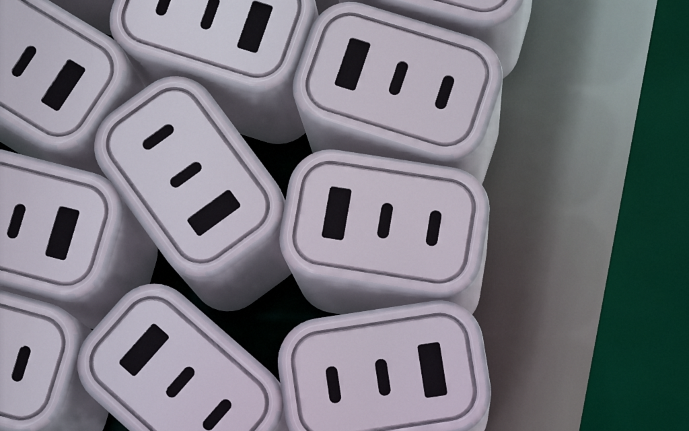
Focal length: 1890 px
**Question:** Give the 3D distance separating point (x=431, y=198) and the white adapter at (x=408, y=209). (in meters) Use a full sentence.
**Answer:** The vector from point (x=431, y=198) to the white adapter at (x=408, y=209) has a length of 0.006 m.

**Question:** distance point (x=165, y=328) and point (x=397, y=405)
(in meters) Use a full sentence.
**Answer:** From point (x=165, y=328) to point (x=397, y=405) it is 0.053 m.

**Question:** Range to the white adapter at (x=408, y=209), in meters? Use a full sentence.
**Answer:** The distance between the lens and the white adapter at (x=408, y=209) is 0.410 m.

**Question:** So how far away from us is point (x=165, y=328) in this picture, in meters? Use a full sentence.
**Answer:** In camera coordinates, point (x=165, y=328) has a depth of 0.408 m.

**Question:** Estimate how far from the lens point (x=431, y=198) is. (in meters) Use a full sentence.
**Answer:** Measured from the camera, point (x=431, y=198) is 0.410 m away.

